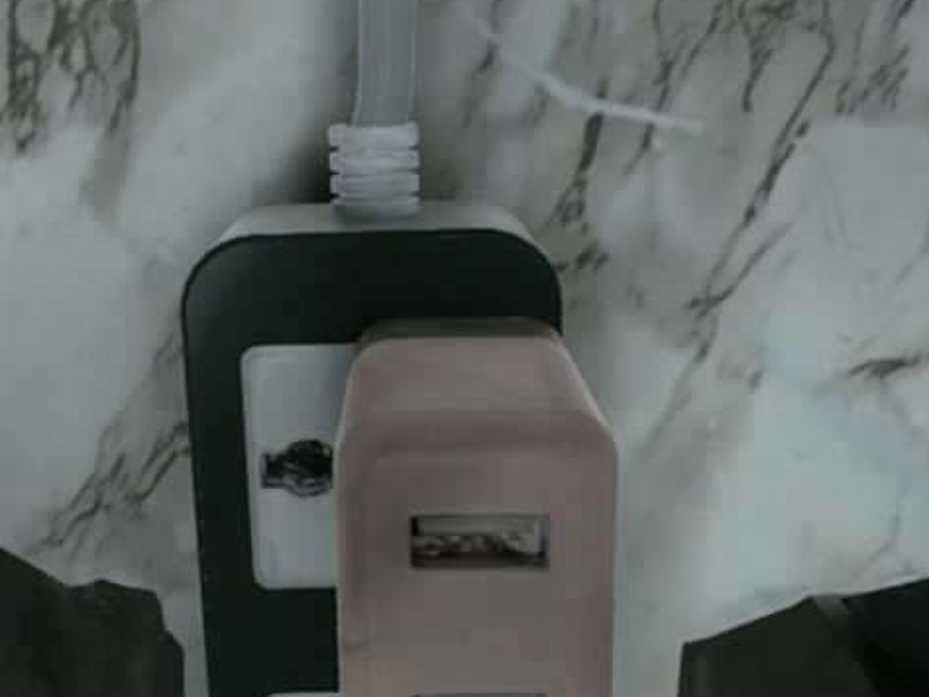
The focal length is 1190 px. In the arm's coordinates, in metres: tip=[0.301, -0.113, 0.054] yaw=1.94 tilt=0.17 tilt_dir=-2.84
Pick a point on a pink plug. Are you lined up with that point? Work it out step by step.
Pink plug: pixel (464, 523)
Going straight down, the gripper lands at: (449, 602)
Gap right in the image ≈ 0.001 m
Gap up in the image ≈ 0.007 m
Image right, in the arm's axes = (cos(yaw), sin(yaw)) = (cos(1.94), sin(1.94)) = (-0.361, 0.933)
Image up, in the arm's axes = (-sin(yaw), cos(yaw)) = (-0.933, -0.361)
Move = gap right × image right + gap up × image up = 0.001 × (-0.361, 0.933) + 0.007 × (-0.933, -0.361) = (-0.007, -0.002) m
Goal = tip + move = (0.301, -0.113) + (-0.007, -0.002) = (0.294, -0.115) m
Length of the move = √((-0.007)² + (-0.002)²) = 0.007 m
Lined up (within 0.02 m)? 0.007 < 0.02, so yes
